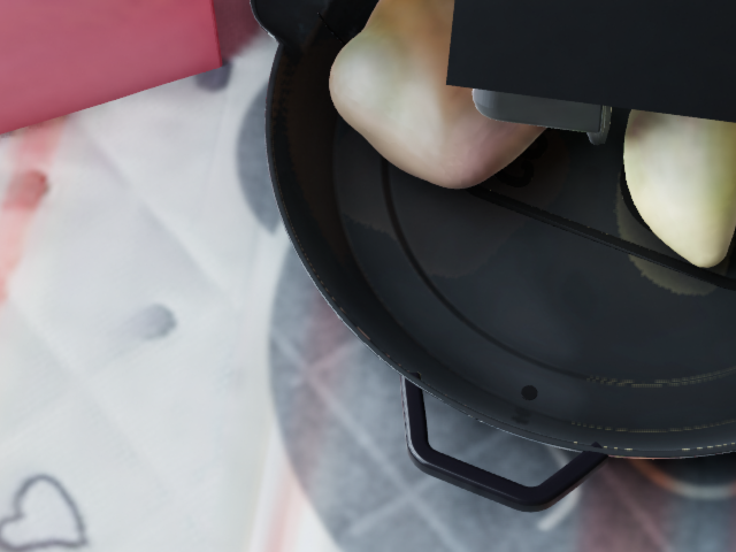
Query: From this vantage point, how far off is the spot at pixel (544, 484)?
Result: about 435 millimetres
Query: From this vantage point, how far off is the spot at pixel (382, 184)?
Result: about 488 millimetres
Query: From this vantage point, how far off is the spot at pixel (488, 283)?
Result: about 477 millimetres
Query: From this vantage point, how far off is the spot at pixel (324, 175)?
Result: about 487 millimetres
Query: From this vantage point, how far off is the spot at pixel (528, 423)?
Result: about 453 millimetres
Query: From this vantage point, how far off is the spot at pixel (296, 382)?
Result: about 470 millimetres
Query: is the camera less than 200 millimetres away from the spot at pixel (146, 15)
Return a boolean.
Result: false
Query: How far would I have to move to get from the spot at pixel (146, 15) to the spot at pixel (528, 423) in a straight line?
Result: about 119 millimetres
